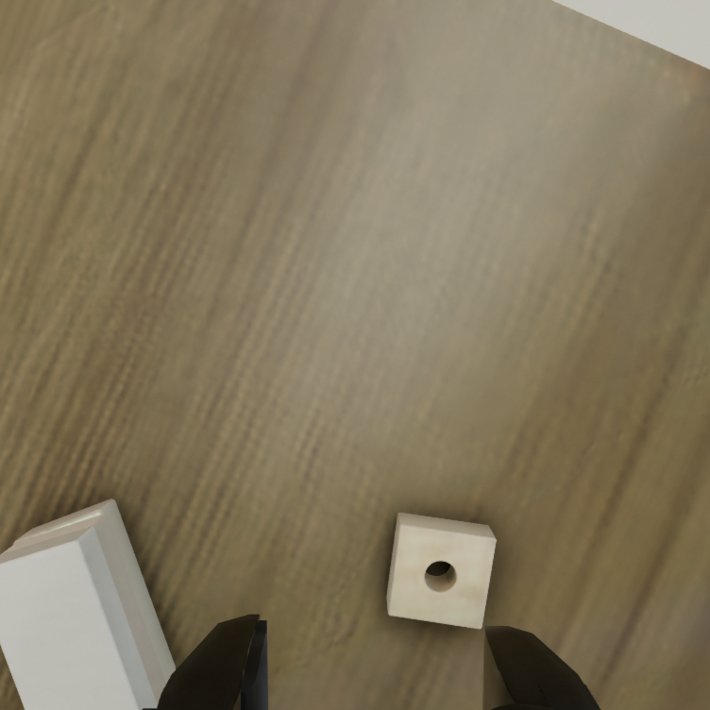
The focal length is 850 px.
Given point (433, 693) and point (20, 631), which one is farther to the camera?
point (433, 693)

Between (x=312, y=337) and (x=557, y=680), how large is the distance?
0.444 feet

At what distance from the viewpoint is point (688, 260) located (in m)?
0.270

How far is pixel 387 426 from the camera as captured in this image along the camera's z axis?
275 millimetres

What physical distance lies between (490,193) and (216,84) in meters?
0.092

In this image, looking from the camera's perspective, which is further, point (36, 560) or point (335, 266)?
point (335, 266)

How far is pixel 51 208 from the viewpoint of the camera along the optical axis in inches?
10.64

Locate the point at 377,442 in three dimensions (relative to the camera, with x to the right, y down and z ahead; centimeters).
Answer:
(0.7, 2.8, 27.5)

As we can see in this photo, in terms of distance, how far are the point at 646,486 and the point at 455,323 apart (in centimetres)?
8.2

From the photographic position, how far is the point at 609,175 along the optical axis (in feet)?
0.880

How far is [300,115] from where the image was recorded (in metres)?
0.268

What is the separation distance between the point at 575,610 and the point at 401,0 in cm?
20.3

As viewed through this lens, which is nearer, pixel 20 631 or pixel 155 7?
pixel 20 631

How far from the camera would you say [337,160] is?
26.9 cm

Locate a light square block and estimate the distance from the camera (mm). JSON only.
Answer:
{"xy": [432, 539], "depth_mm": 262}

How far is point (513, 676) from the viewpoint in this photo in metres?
0.173

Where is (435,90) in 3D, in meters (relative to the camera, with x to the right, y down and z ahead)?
(0.025, -0.083, 0.267)

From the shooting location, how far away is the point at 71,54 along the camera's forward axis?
26.6 centimetres
